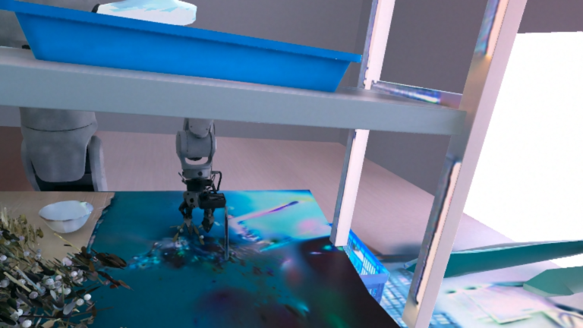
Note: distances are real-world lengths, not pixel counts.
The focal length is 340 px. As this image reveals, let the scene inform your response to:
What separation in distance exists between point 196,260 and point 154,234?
0.172m

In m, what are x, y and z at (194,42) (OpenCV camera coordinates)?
(-0.139, -0.174, 0.491)

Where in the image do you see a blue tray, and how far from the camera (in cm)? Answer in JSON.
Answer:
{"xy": [155, 42], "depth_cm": 47.7}

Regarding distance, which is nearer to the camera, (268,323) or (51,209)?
(268,323)

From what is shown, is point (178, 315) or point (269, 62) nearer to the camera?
point (269, 62)

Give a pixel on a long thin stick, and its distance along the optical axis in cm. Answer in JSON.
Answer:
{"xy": [225, 236], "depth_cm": 96.8}

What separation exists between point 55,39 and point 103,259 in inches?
13.70

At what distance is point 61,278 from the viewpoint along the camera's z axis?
55.4 centimetres

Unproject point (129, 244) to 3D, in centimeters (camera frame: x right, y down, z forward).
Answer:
(-42.2, 20.9, 88.8)

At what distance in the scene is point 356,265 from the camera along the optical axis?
1.803m

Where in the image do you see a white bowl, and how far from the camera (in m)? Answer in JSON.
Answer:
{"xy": [59, 214], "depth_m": 0.924}

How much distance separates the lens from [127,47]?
471 millimetres

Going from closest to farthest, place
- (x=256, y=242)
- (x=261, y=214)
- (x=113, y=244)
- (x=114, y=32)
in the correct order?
1. (x=114, y=32)
2. (x=113, y=244)
3. (x=256, y=242)
4. (x=261, y=214)

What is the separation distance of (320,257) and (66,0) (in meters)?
1.063

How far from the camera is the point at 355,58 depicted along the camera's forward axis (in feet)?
1.855

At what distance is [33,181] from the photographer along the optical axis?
1.253m

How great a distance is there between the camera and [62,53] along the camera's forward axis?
1.490 ft

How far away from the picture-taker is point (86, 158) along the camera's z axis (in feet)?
4.120

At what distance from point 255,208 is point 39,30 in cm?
85.3

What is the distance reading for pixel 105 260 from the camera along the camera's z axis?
0.573m
